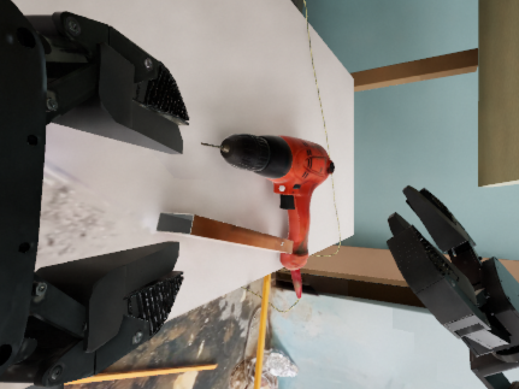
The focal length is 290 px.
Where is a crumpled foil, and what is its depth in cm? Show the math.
Location: (277, 365)
Opposite edges: (266, 358), (297, 374)
Span in pixels = √((297 − 266)² + (374 − 358)²) = 35 px
True span ≈ 15.9 cm
Distance = focal length × true span / span in pixels = 290 × 15.9 / 35 = 131.7 cm
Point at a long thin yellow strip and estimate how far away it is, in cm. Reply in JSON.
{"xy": [98, 376], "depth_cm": 71.9}
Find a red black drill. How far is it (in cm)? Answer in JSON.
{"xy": [295, 177], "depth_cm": 40.5}
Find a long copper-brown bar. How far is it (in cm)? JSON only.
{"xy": [247, 237], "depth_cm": 32.4}
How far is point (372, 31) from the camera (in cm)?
154.9
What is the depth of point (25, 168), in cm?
6.3
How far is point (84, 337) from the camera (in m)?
0.098
